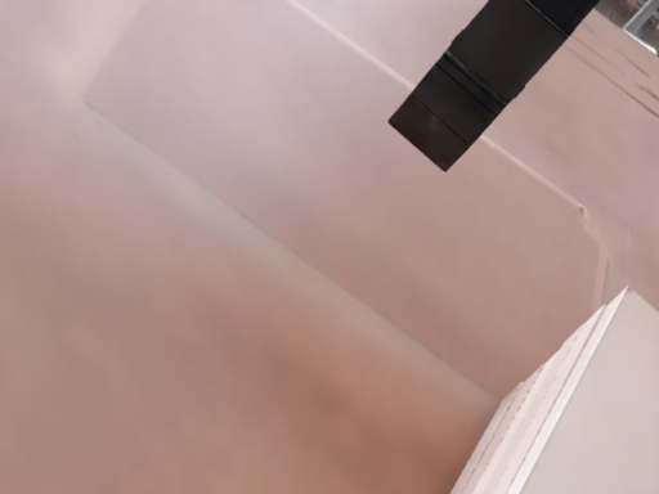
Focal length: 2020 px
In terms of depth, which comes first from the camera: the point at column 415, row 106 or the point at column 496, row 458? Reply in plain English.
Of the point at column 415, row 106 and the point at column 496, row 458, nearest the camera position is the point at column 415, row 106.
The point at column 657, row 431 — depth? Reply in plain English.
From where the picture was taken, the point at column 657, row 431 is about 86.6cm away.
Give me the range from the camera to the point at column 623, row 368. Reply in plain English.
Seen from the camera, the point at column 623, row 368 lies at a depth of 88.7cm.
